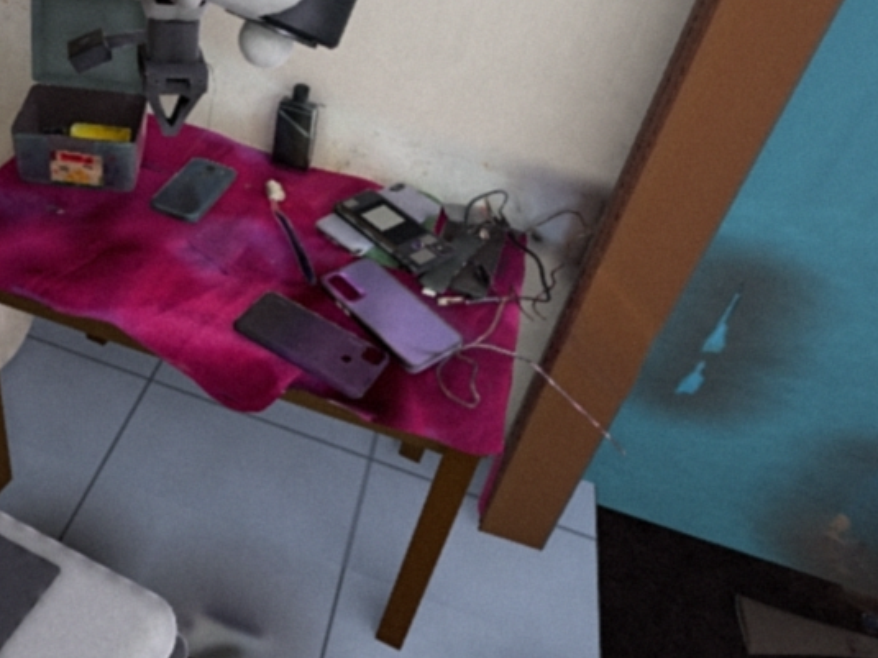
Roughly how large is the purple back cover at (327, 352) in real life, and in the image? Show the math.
Actual size ≈ 15.6 cm
Edge pixels: (247, 308), (375, 378)
Size in the image = √((375 - 247)² + (378 - 308)²) = 146 px
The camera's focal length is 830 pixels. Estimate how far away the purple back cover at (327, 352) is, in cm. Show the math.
Distance from the camera = focal length · actual size / size in the image = 830 · 15.6 / 146 = 88.7 cm
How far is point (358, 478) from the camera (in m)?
1.274
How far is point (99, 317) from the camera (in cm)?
84.7
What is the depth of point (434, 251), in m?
0.970
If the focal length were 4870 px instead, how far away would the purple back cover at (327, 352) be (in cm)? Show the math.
Distance from the camera = focal length · actual size / size in the image = 4870 · 15.6 / 146 = 520.4 cm
